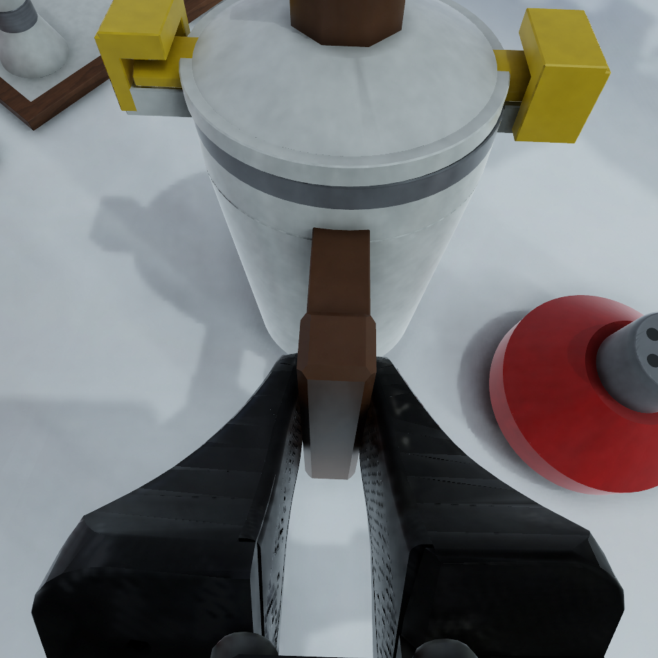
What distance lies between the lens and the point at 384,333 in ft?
0.53

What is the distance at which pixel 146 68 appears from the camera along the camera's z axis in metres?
0.11

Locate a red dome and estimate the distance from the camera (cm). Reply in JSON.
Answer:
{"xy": [565, 415], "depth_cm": 16.3}

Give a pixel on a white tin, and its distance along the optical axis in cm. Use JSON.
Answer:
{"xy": [294, 240], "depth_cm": 11.2}

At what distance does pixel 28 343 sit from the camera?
0.644ft

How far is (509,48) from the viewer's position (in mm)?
271

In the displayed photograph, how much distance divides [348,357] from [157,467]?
0.404ft

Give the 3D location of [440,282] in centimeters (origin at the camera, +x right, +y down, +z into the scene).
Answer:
(4.8, -2.0, 21.8)

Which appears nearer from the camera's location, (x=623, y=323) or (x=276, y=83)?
(x=276, y=83)

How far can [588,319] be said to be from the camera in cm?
17.2

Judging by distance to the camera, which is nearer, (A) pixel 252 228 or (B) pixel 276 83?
(B) pixel 276 83

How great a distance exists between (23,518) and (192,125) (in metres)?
0.18

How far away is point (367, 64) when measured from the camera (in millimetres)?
95

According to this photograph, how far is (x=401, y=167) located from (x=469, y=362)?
0.13 metres

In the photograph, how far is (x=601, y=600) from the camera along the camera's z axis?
0.06 meters

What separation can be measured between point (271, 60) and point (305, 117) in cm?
1.5

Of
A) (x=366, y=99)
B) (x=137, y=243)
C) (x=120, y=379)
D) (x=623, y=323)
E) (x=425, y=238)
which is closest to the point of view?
(x=366, y=99)

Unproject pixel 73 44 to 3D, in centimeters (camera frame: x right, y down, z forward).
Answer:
(-12.2, -13.6, 24.3)

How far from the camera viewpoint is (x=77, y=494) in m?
0.18

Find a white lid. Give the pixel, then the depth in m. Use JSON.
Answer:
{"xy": [332, 65], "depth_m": 0.095}

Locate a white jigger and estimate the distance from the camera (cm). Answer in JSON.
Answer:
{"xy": [30, 57], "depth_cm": 22.7}
